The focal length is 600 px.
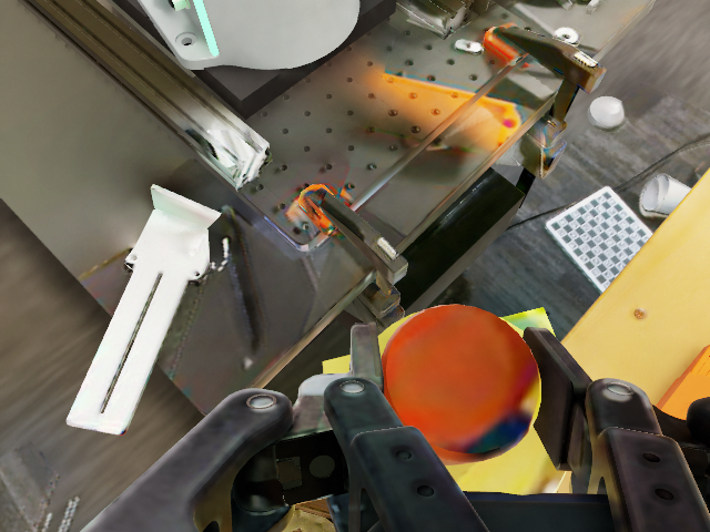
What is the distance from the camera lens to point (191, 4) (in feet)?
1.478

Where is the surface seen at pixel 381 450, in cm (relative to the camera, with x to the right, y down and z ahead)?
(0.4, 2.9, 9.4)

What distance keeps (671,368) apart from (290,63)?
34.6 centimetres

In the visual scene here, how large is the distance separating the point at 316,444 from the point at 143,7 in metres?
0.476

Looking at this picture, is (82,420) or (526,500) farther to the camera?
(82,420)

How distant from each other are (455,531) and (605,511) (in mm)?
29

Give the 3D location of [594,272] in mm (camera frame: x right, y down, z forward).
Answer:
(541, 14, 1350)

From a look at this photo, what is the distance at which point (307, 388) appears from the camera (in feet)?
0.443

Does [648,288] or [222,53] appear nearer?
[648,288]

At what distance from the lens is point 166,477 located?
0.309 ft

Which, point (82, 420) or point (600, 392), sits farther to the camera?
point (82, 420)

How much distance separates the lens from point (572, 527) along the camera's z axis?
0.288 ft

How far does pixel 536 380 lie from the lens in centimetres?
14.7

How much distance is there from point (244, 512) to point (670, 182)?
4.697ft

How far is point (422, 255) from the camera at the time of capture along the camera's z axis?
607 mm

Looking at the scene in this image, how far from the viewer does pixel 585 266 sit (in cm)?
135.5

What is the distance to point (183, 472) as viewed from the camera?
3.75 inches

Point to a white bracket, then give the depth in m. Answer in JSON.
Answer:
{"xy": [172, 220], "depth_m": 0.464}
